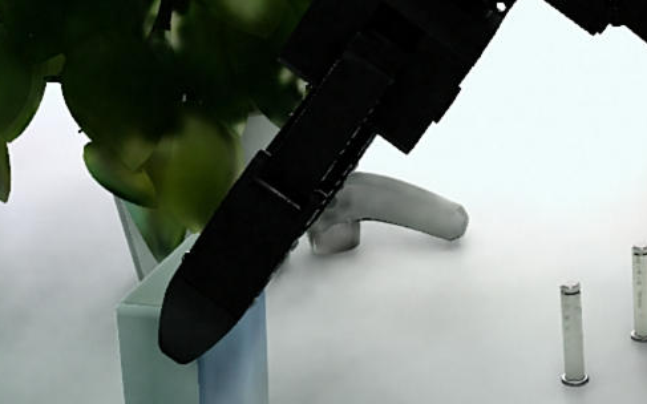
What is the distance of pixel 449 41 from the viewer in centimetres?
33.6

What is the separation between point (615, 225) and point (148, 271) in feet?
1.141

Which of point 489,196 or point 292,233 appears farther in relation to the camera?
point 489,196

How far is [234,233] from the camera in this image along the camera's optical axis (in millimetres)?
348

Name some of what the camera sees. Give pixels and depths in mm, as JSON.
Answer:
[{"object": "curved gray handle", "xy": [377, 206], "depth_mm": 798}, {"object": "pin", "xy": [571, 301], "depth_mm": 551}]

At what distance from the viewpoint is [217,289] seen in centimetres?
35.5

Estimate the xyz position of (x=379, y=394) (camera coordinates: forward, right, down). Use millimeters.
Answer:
(587, 31, 107)

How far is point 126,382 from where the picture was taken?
1.342 feet

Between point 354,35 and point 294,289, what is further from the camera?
point 294,289

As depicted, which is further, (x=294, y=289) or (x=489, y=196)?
(x=489, y=196)

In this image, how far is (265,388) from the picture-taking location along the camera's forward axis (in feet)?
1.575

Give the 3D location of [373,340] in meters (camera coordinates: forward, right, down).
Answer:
(0.654, 0.031, 0.086)

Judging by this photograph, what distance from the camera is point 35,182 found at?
3.716 feet

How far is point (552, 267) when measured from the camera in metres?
0.728

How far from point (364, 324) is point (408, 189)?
0.500ft

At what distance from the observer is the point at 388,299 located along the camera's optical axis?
712 millimetres

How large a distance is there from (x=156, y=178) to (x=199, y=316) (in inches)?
12.49

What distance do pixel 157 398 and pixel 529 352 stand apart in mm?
273
